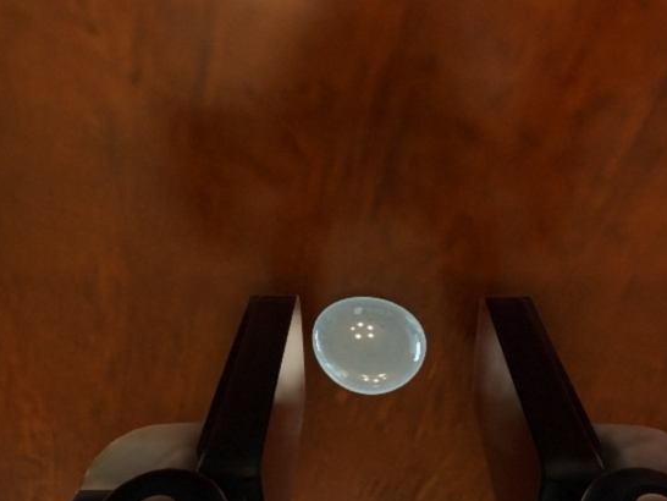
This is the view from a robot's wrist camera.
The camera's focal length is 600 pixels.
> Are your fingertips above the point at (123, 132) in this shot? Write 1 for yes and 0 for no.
0.
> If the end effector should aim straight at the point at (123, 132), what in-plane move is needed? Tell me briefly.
3.9 centimeters left and 3.2 centimeters up.
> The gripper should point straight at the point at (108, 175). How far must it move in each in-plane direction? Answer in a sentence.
Adjust 4.3 centimeters left and 2.6 centimeters up.
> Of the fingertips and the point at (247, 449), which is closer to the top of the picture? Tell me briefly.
The fingertips are closer to the top edge than the point at (247, 449).
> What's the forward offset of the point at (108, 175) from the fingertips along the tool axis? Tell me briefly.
Around 0.8 centimeters to go.
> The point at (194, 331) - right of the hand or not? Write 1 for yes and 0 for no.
0
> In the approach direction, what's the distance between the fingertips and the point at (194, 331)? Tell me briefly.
About 0.8 centimeters.
